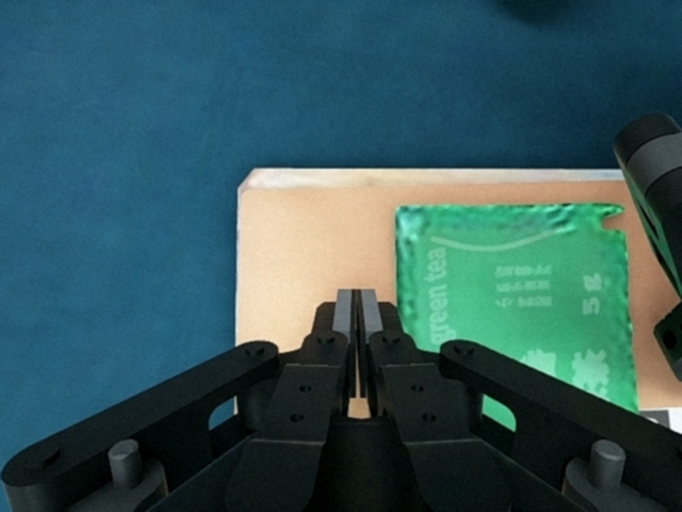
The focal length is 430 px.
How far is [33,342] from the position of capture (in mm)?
177

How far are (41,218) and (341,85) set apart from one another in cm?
14.2

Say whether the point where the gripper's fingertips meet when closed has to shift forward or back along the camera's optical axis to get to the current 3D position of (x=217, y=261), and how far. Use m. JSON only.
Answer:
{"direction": "forward", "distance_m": 0.026}

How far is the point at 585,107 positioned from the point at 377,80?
3.59 inches

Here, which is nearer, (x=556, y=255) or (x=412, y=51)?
(x=556, y=255)

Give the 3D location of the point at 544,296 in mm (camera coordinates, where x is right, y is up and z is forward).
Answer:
(77, -15, 163)

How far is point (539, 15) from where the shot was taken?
0.640 feet

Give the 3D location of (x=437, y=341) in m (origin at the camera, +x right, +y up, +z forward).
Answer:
(0.036, -0.032, 0.163)

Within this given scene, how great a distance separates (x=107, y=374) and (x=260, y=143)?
4.50 inches

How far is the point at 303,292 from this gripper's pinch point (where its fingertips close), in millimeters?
27

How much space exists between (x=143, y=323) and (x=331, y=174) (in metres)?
0.099

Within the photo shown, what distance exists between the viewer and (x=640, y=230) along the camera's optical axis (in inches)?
6.77

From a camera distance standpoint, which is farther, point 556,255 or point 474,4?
point 474,4

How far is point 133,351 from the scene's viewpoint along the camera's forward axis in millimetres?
175

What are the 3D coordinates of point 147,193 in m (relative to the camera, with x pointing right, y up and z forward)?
(-0.083, 0.027, 0.185)

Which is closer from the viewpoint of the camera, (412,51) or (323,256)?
(323,256)

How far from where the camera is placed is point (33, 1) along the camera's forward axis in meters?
0.200

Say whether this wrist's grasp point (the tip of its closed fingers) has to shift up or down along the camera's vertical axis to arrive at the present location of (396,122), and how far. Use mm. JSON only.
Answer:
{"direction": "up", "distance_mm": 82}

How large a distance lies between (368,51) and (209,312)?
0.437ft

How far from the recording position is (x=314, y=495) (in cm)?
6.0

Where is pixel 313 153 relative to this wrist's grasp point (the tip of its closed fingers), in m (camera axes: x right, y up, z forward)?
(-0.017, 0.068, 0.032)

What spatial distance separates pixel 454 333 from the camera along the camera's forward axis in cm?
16.2

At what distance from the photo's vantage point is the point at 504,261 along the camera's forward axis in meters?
0.166

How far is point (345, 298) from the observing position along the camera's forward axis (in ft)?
0.482
